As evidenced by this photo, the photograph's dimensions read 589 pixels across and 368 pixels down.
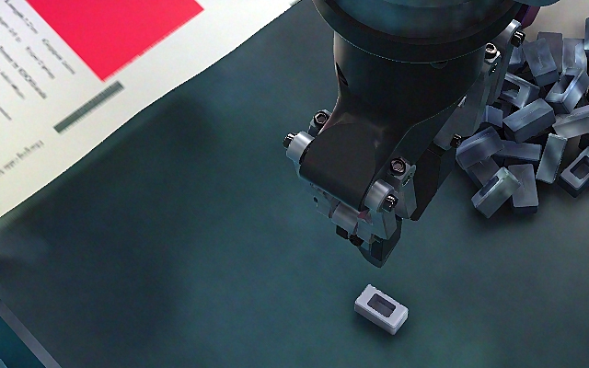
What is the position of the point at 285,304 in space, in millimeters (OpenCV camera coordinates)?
(-4, 49, 899)

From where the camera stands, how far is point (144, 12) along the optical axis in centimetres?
96.3

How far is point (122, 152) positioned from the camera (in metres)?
0.931

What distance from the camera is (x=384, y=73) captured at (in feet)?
2.251

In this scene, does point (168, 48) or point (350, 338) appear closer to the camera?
point (350, 338)

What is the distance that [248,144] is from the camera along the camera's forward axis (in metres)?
0.933

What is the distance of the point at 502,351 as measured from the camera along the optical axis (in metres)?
0.889

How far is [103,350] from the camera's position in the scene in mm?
889

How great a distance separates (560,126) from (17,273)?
0.763 feet

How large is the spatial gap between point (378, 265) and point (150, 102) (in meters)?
0.159

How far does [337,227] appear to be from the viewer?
0.800 metres

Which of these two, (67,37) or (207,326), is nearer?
(207,326)

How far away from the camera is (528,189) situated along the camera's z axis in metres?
0.914

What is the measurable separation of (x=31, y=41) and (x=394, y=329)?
8.13 inches

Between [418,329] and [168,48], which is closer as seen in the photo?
[418,329]

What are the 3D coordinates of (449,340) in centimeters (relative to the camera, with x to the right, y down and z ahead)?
(6.2, 6.3, 89.1)

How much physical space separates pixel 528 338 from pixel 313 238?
3.84 inches
